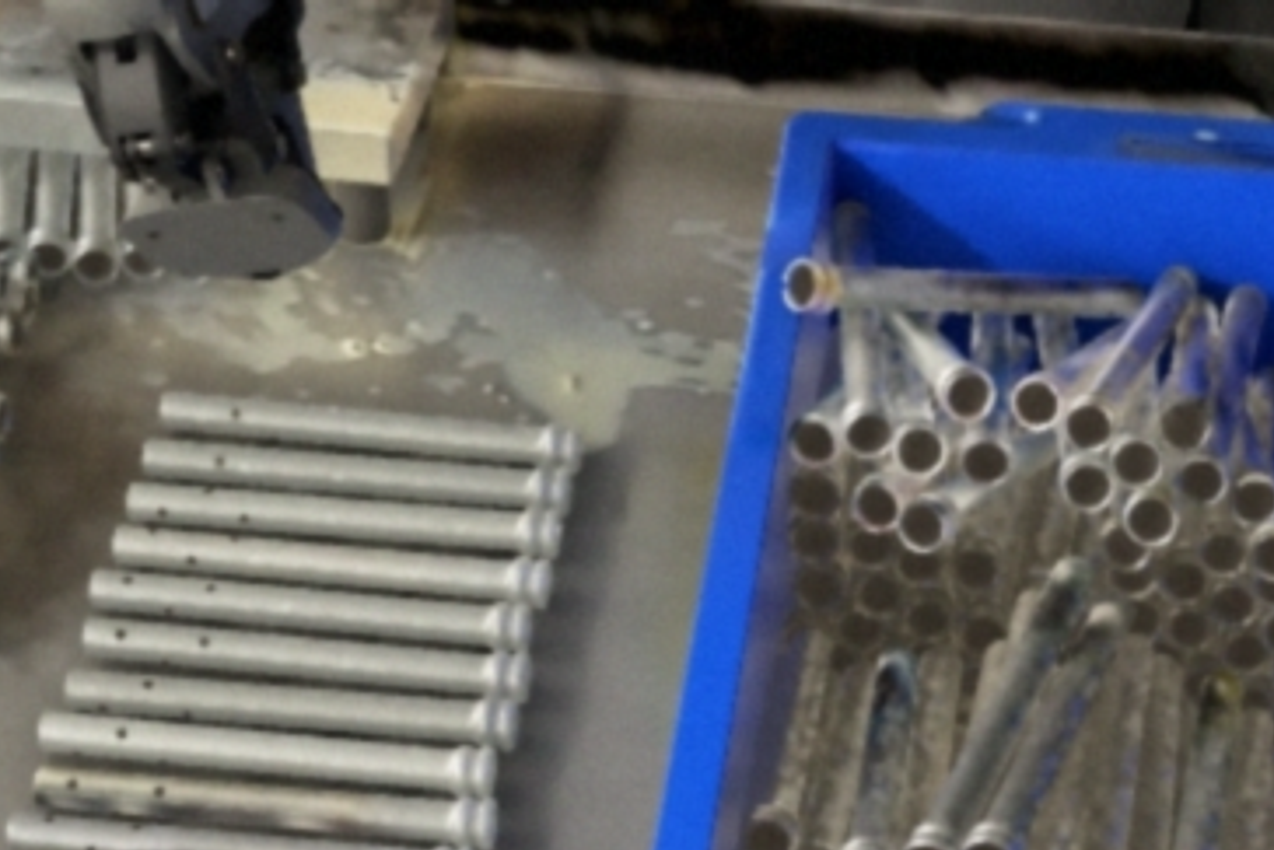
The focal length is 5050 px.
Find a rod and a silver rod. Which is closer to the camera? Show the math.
Rod: at (1006, 718), depth ≈ 126.8 cm
Silver rod: at (190, 694), depth ≈ 142.4 cm
Comparison: 126.8 < 142.4
Closer: rod
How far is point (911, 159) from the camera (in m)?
1.429
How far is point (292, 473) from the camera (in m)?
1.502
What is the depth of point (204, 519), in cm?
149.0
